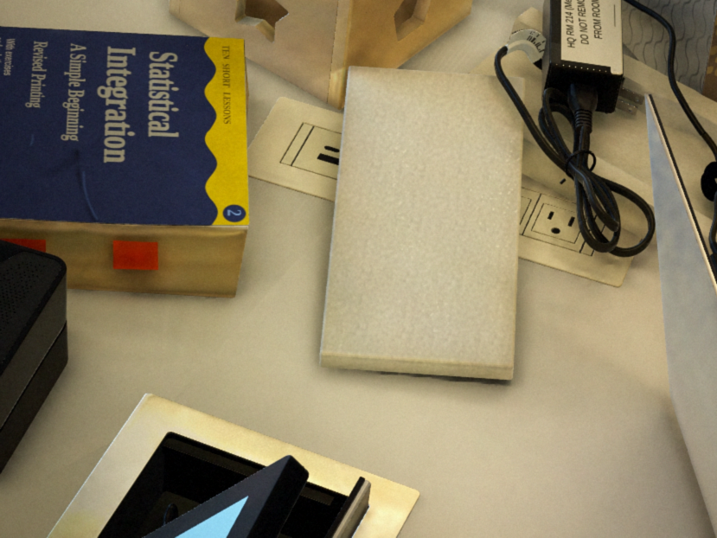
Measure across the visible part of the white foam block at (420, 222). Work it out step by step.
True size ≈ 10.7 cm
Edge pixels: (333, 216), (519, 229)
Apparent size = √((519 - 333)² + (229 - 216)²) = 186 px
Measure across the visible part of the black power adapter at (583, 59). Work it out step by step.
True size ≈ 5.1 cm
Edge pixels: (542, 59), (623, 59)
Apparent size = 623 - 542 = 81 px
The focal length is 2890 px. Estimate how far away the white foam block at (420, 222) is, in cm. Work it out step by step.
Distance = focal length · true size / apparent size = 2890 · 10.7 / 186 = 166.3 cm
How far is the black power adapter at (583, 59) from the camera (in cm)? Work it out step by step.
Distance = focal length · true size / apparent size = 2890 · 5.1 / 81 = 182.0 cm
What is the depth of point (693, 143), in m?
1.763
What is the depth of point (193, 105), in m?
1.685
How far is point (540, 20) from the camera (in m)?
1.812
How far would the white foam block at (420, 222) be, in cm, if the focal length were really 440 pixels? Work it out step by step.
Distance = focal length · true size / apparent size = 440 · 10.7 / 186 = 25.3 cm
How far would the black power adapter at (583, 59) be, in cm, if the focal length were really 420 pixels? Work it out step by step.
Distance = focal length · true size / apparent size = 420 · 5.1 / 81 = 26.4 cm
